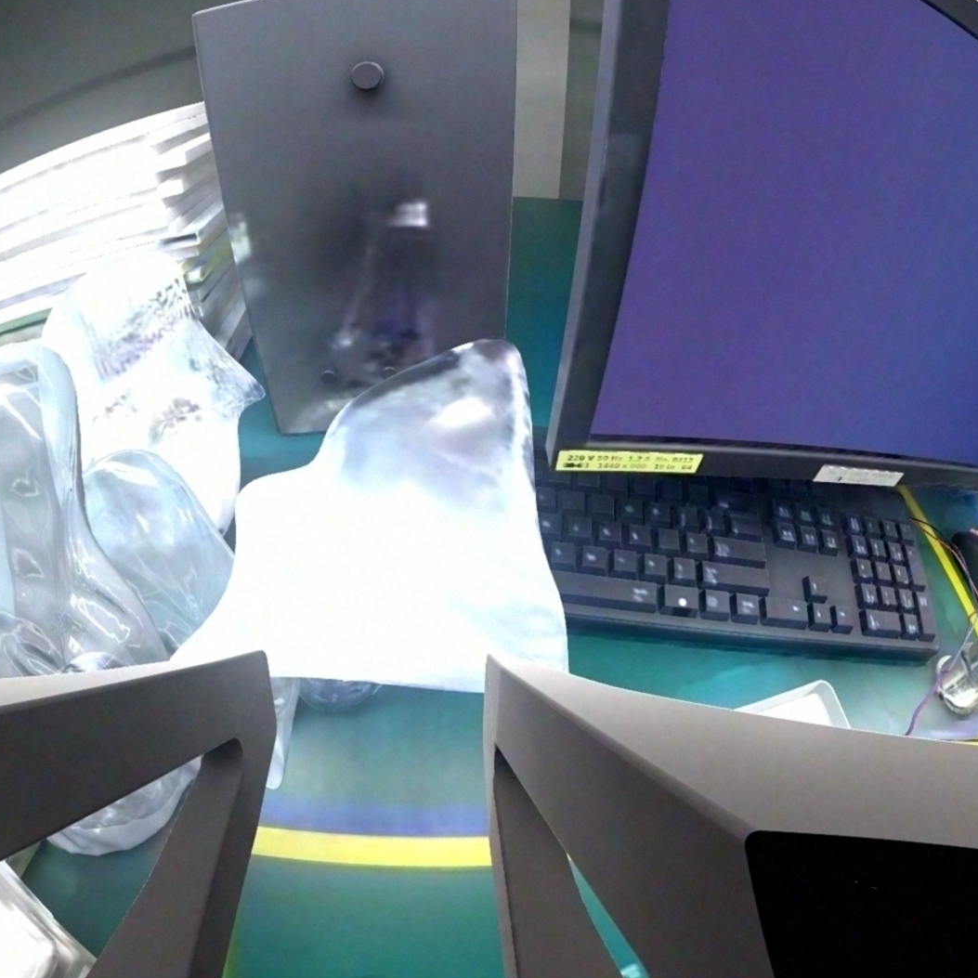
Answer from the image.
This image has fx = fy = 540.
What move in the plane normal to the approach direction makes the tool tip face the spot at <470, 267> head-on?
=> Right: 3.1 centimeters / up: 13.0 centimeters.
vertical offset of the computer case at <310, 112> from the tool axis in the gripper's frame?
=> Up: 21.9 centimeters.
What's the distance between the gripper's fingertips and the white wrapping at <409, 543>?
=> 11.6 centimeters.
Is the computer case at <310, 112> left or right of the robot hand?
=> Left.
What's the vertical misalignment between the gripper heading and the spot at <418, 146>, seen in the wrist cam?
=> Up: 19.9 centimeters.
How far is the fingertip position from the spot at <538, 528>?
=> 13.2 centimeters.
